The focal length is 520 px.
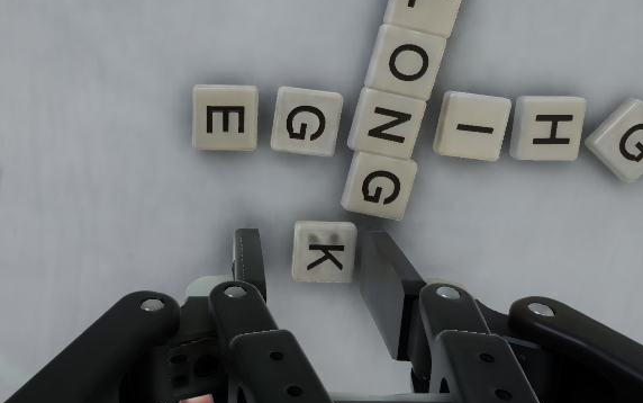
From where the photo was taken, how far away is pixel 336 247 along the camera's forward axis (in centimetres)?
17.1

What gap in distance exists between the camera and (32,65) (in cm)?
13.8

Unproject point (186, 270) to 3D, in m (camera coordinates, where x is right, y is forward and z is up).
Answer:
(-0.046, 0.170, -0.022)

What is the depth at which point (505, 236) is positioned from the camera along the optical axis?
0.186 m

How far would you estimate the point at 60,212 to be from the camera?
15.5 centimetres

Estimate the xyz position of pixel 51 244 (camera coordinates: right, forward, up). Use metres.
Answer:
(-0.087, 0.158, -0.014)

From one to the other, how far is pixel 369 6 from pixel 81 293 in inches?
5.04

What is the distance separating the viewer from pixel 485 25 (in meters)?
0.161

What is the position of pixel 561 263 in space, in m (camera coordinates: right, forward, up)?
(0.076, 0.194, -0.019)

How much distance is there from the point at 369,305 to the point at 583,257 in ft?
0.253

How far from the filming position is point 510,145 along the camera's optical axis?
6.86 inches

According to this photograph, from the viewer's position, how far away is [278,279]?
0.177m

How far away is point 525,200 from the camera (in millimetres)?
183

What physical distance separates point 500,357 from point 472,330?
0.58 inches

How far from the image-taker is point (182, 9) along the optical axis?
0.465ft
